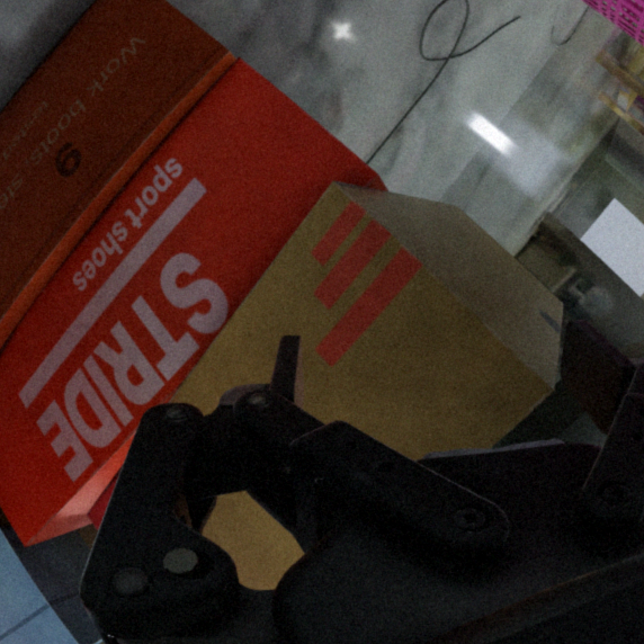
Prompt: Work out how far the orange shoe box at pixel 37,169 is from the camera's viewpoint.
Response: About 27.2 centimetres.

Prompt: Which one is closer to the lens, point 19,196 or point 450,502, in this image?
Response: Point 450,502.

Prompt: From where this photo was taken, how far away is point 57,18?
Response: About 26.6 centimetres.

Prompt: Depth to point 186,30, please.
Response: About 24.9 centimetres.

Prompt: Could you tell me how far apart point 377,449 and the orange shoe box at pixel 37,169 really are?
Response: About 28.3 centimetres.

